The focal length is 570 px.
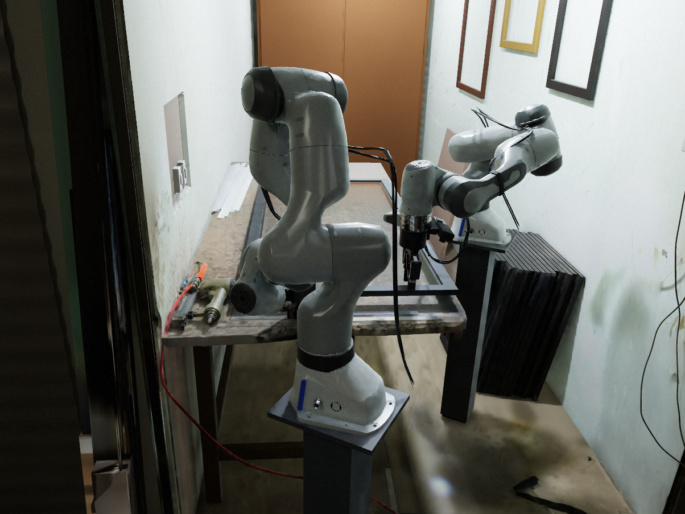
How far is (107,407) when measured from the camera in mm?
1339

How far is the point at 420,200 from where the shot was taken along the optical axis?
4.869ft

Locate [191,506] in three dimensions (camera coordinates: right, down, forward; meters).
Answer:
(-0.488, 0.807, 1.852)

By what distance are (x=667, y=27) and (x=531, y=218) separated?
117.2 centimetres

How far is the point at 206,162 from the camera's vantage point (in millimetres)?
2220

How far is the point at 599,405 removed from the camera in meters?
2.214

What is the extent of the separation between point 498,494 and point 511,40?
225.0 centimetres

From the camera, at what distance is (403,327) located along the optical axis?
1.539m

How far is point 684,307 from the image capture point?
68.10 inches

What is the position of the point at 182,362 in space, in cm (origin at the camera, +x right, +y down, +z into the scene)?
(-48.1, 31.6, 172.2)

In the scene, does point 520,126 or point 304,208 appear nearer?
point 304,208

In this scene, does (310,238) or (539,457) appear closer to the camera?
(310,238)

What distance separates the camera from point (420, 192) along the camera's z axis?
147.6cm

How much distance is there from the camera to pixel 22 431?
168.2 centimetres

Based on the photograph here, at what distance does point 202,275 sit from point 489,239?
3.365 feet

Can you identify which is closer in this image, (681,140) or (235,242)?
(681,140)

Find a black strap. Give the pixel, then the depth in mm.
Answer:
(563, 507), 1994 mm

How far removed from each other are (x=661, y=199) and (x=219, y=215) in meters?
1.587
